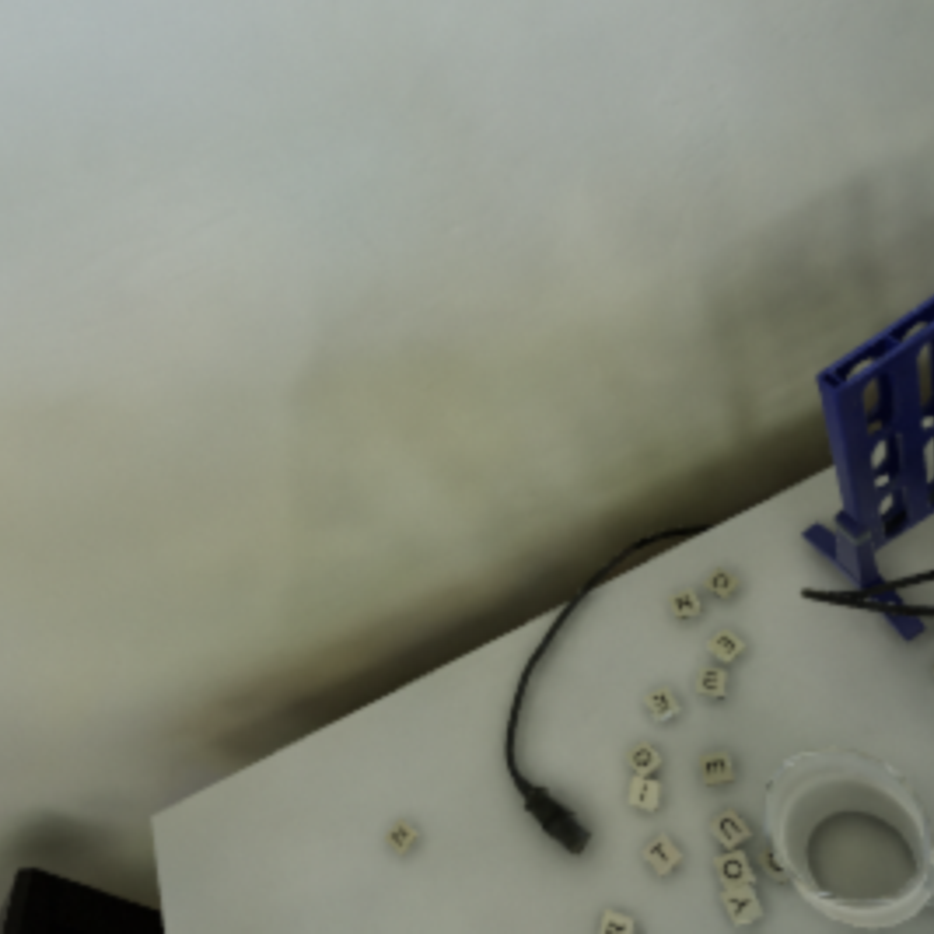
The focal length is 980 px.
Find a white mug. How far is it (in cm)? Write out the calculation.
Location: (876, 827)
Opposite edges: (817, 909), (929, 820)
Size in pixels = sqrt((929 - 817)^2 + (909 - 820)^2) = 143 px
Physical size: about 8.0 cm
Distance from the camera = focal length * physical size / size in pixels = 980 * 8.0 / 143 = 54.8 cm
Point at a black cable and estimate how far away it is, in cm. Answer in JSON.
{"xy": [554, 823], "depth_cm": 67.3}
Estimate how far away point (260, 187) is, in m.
0.55
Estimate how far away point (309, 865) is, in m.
0.76
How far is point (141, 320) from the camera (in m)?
0.59
